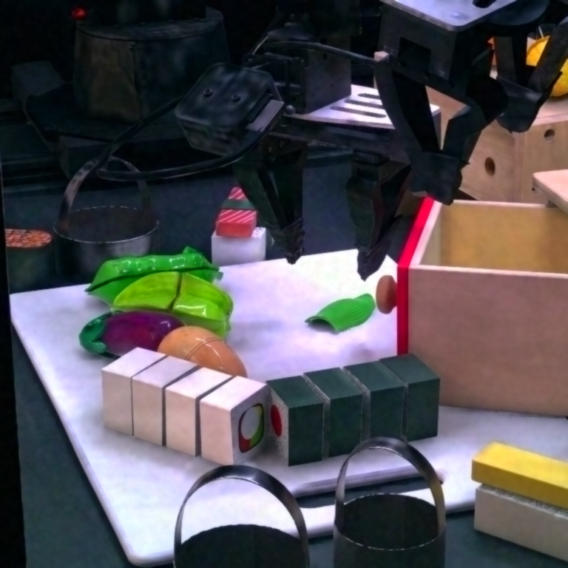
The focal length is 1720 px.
Prompt: Depth to the surface at 462,88, please. Report lengths in inches.
Response: From the lens, the surface at 462,88 is about 27.7 inches away.

Prompt: How far from the camera would you say the dark green block at 304,430 is (inches)?
Response: Along the camera's viewing axis, the dark green block at 304,430 is 36.7 inches out.

Prompt: What distance separates the white sushi slice at 149,402 from the camera (inches)?
Response: The estimated depth of the white sushi slice at 149,402 from the camera is 37.6 inches.

Prompt: How much farther away does the corn husk leaf at 335,315 sit than the small metal container at 414,544 (inches)?
Response: How much farther the corn husk leaf at 335,315 is than the small metal container at 414,544 from the camera: 9.6 inches.

Prompt: Range to the surface at 140,137 (inches)?
Response: The z-distance from the camera to the surface at 140,137 is 54.3 inches.

Prompt: Depth reading at the surface at 319,251 (inches)?
Response: The surface at 319,251 is at a depth of 49.6 inches.

